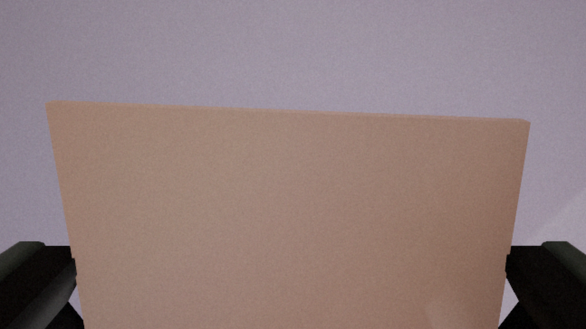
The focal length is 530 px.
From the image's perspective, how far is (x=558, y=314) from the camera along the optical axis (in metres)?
0.068

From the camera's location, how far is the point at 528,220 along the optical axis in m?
0.154

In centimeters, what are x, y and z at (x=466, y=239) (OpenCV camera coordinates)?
(2.8, 1.2, 8.5)

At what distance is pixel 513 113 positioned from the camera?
5.80 inches

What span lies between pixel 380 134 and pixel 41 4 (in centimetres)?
10.9

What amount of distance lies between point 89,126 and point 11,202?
0.092 m

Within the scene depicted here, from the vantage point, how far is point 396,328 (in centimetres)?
9.0

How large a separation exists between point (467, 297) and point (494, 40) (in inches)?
3.24

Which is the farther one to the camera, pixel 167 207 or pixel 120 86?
pixel 120 86

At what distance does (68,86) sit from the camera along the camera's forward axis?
148 millimetres

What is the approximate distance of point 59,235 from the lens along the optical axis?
6.20 inches

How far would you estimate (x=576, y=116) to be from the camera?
5.79 inches

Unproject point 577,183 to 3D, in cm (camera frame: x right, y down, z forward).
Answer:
(8.2, 0.5, 15.1)

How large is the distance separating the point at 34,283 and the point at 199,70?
0.081m

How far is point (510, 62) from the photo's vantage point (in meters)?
0.144

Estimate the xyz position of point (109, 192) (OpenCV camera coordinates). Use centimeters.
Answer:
(-2.9, 0.4, 8.4)

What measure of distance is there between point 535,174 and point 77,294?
14.0 centimetres

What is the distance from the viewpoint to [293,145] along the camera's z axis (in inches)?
3.20

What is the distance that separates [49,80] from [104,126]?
0.079 metres

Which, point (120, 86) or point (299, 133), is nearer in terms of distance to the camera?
point (299, 133)

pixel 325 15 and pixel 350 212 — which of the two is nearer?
pixel 350 212
